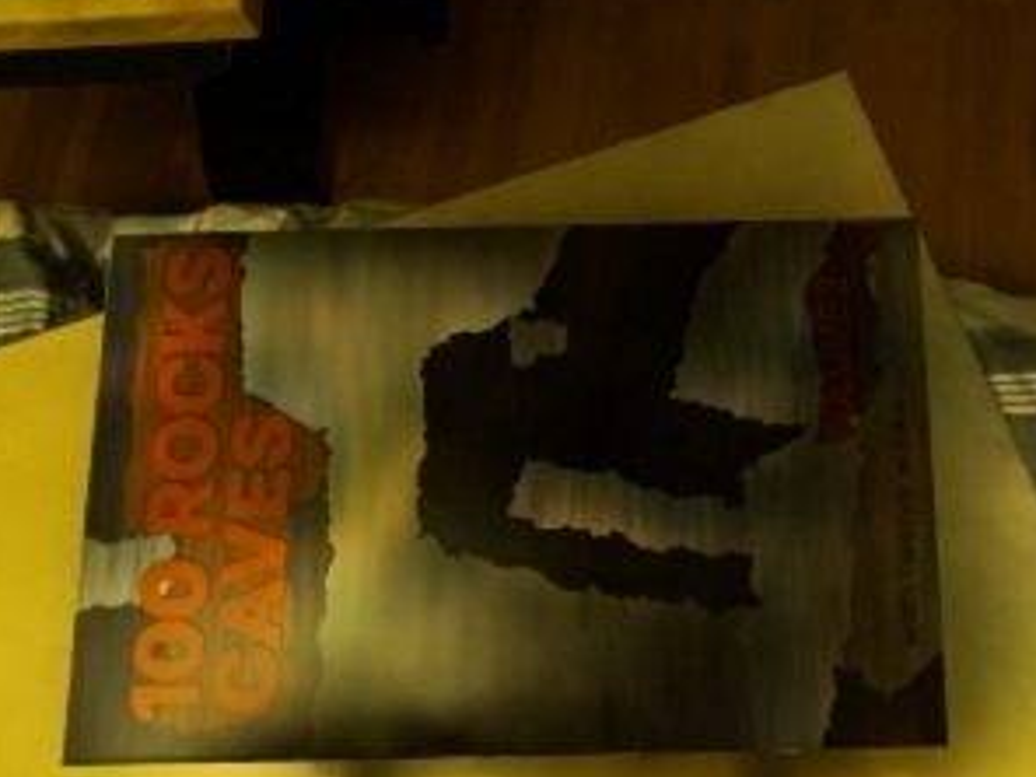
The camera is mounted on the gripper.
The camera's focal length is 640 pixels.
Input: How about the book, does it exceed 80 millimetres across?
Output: yes
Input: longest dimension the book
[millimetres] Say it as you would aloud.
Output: one hundred sixty-nine millimetres
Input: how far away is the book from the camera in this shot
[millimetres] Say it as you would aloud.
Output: one hundred twenty-nine millimetres
